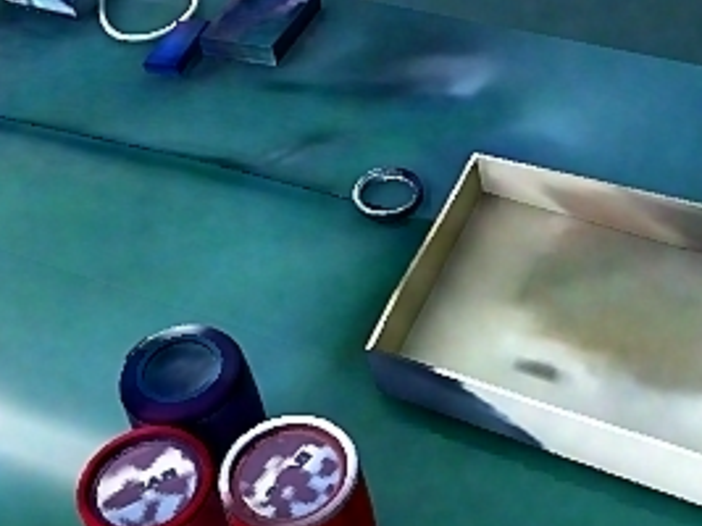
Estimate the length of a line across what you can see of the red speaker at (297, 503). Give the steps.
Real size ~ 7.4 cm
Edges: (229, 524), (365, 483)
Size in pixels = sqrt((365 - 229)**2 + (524 - 483)**2) = 142 px
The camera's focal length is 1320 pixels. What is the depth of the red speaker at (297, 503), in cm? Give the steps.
Distance = focal length * real size / size in pixels = 1320 * 7.4 / 142 = 68.8 cm
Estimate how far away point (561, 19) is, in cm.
231.6
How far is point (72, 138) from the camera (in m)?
1.054
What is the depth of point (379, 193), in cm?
96.1
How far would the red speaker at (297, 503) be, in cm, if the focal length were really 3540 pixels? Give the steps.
Distance = focal length * real size / size in pixels = 3540 * 7.4 / 142 = 184.5 cm
